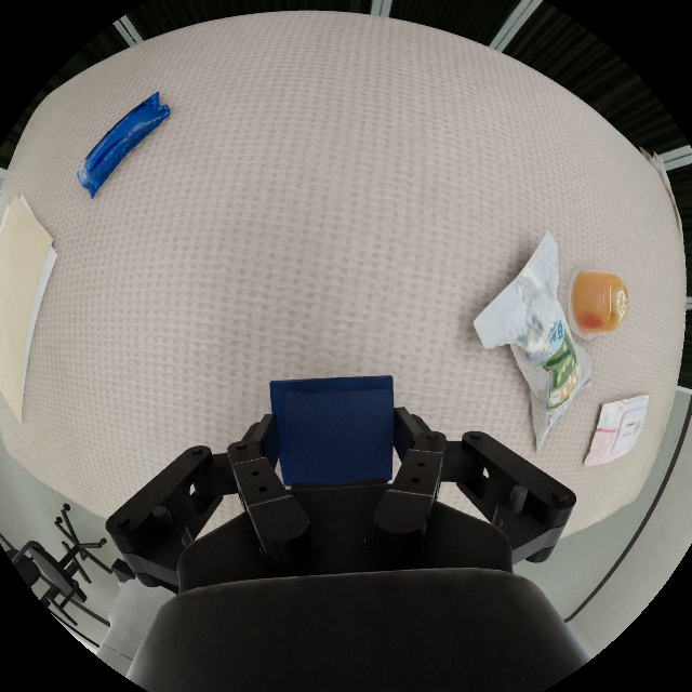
The point at (599, 330) appears at a camera distance of 20 cm.
The estimated depth of the blue snack packet @ (101, 164) from the camera is 16 cm.
The direct distance between the point at (216, 553) and the orange fruit jelly cup @ (594, 290) works out to 33 cm.
The distance between the camera and the silver snack bag @ (519, 304) comes out to 19 cm.
When the point at (216, 553) and the point at (492, 311) are compared by camera distance, the farther is the point at (492, 311).
The photo places the orange fruit jelly cup @ (594, 290) at a depth of 19 cm.
